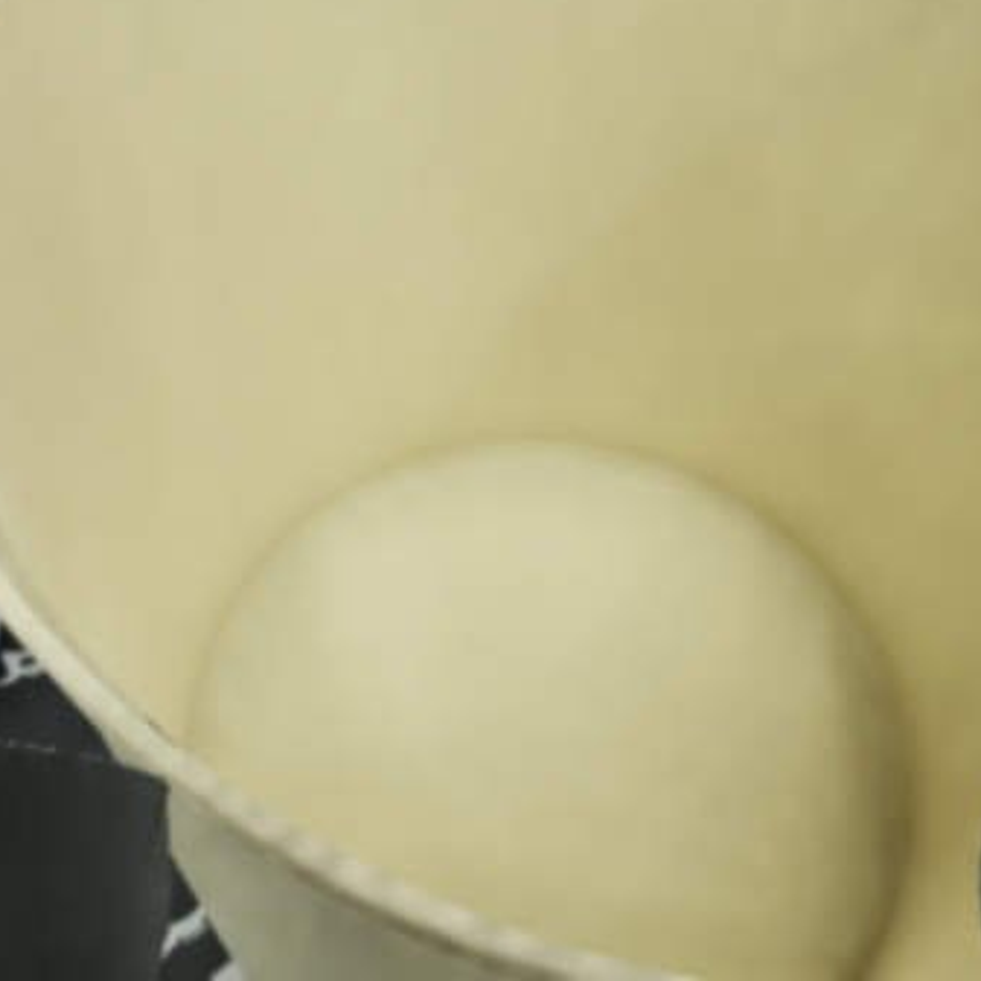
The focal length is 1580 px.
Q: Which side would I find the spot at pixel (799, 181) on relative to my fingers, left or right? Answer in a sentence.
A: In this image, the spot at pixel (799, 181) sits on the gripper's right.
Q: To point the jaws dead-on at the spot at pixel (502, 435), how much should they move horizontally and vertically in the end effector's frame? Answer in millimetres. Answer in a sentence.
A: The sideways and vertical offset from the gripper's axis to the spot at pixel (502, 435) is 5 mm to the right and 145 mm down.
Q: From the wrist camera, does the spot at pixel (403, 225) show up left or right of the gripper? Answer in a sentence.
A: To grasp the spot at pixel (403, 225), the jaws have to slide left.
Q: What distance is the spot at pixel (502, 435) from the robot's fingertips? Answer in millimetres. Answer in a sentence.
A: The distance from the fingertips to the spot at pixel (502, 435) is 343 mm.
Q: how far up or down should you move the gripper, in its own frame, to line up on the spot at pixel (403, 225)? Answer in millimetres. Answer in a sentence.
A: The TCP, moving up or down in the gripper's own frame to center on the spot at pixel (403, 225), needs to go 61 mm down.
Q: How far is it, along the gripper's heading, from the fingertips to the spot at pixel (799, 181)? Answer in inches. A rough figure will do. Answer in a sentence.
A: The remaining forward travel before the fingers are even with the spot at pixel (799, 181) is 10 in.
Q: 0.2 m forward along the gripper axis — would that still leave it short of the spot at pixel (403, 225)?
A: Yes
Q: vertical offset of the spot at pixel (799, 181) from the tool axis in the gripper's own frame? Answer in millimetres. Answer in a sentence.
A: The TCP, moving up or down in gripper coordinates to center on the spot at pixel (799, 181), needs to go 48 mm down.
